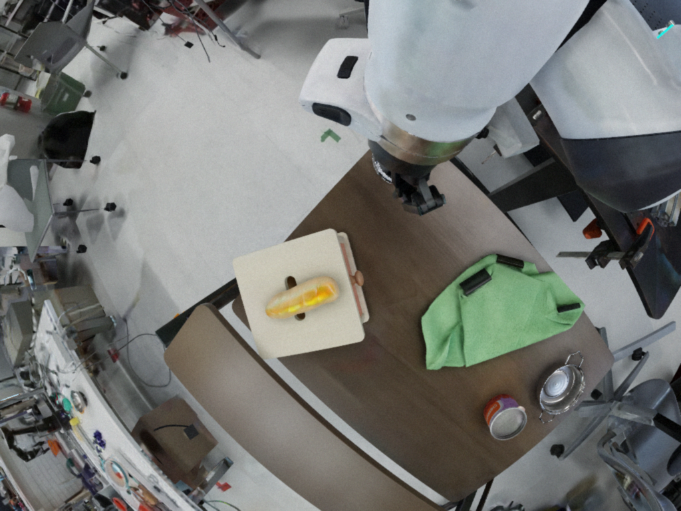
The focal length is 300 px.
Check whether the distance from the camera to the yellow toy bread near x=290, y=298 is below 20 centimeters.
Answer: No
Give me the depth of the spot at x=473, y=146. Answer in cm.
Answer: 109.4
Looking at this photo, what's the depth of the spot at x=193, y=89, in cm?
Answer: 133.2
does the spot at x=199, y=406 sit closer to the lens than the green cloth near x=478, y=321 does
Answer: No
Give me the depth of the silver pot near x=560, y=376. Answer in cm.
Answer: 41.4
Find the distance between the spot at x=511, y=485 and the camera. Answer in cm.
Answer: 106.3
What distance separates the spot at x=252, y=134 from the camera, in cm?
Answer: 126.6
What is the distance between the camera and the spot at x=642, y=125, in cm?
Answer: 7.7
